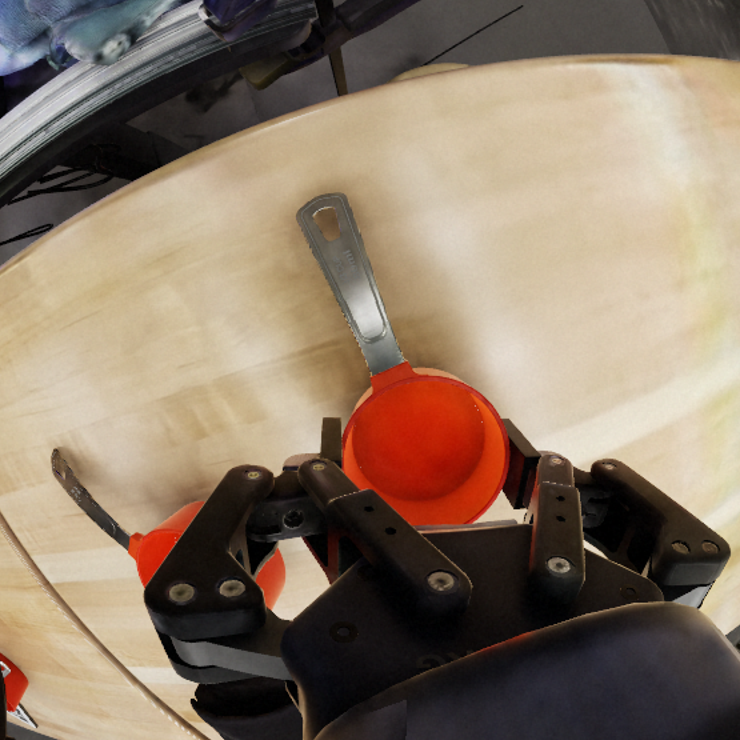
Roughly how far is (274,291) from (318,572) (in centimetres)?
15.7

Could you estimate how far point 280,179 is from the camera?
0.513 feet

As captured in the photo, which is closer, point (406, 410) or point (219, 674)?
point (219, 674)

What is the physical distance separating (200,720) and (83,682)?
130 mm

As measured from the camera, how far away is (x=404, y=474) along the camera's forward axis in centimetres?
17.7

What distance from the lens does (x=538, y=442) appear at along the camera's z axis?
199mm

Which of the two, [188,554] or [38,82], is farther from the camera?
[38,82]

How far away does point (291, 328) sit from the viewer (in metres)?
0.176

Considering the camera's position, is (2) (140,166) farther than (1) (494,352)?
Yes

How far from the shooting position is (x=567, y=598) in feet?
0.220

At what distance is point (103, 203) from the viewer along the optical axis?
0.500 ft

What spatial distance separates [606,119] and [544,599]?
202 mm

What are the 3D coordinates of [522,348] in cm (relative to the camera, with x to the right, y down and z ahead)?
(7.1, -1.0, 18.4)

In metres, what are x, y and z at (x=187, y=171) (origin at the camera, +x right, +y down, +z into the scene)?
(-0.078, -0.085, 0.152)

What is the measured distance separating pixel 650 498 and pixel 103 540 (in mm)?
280

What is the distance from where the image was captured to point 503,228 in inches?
6.59

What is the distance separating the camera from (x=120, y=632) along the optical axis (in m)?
0.236
